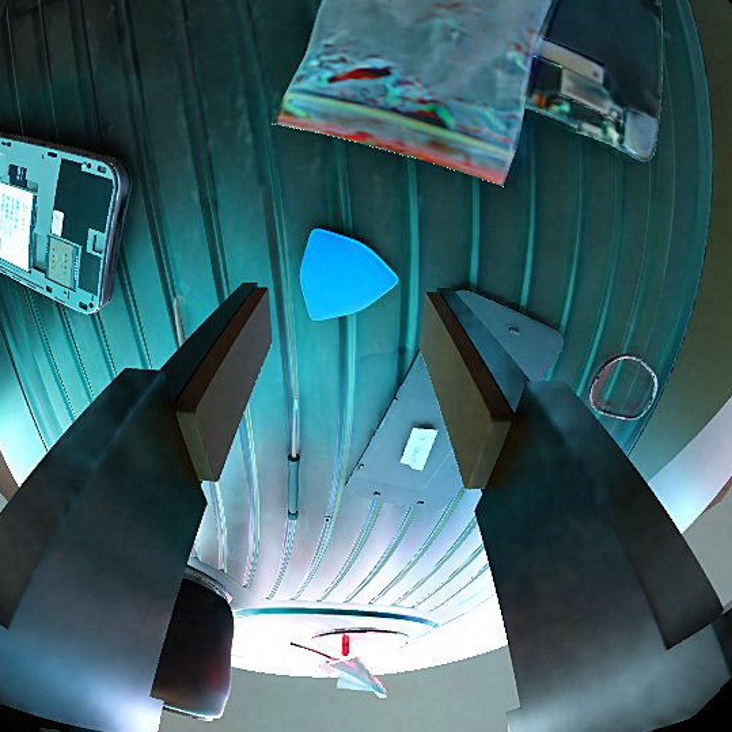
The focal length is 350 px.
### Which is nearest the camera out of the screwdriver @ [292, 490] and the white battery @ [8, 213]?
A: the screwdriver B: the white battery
B

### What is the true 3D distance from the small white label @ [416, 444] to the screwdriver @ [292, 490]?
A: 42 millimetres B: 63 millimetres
B

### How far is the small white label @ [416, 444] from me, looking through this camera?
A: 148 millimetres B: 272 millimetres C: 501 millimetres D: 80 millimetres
A

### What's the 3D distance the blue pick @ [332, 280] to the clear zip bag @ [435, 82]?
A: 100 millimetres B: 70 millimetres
B

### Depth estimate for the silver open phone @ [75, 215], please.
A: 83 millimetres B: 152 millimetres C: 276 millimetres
A

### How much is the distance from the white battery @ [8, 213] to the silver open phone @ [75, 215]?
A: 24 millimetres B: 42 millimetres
B

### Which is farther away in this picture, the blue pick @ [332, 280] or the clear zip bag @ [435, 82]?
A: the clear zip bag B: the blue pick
B

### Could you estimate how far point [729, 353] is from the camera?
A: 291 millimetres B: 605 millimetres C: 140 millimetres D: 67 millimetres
C

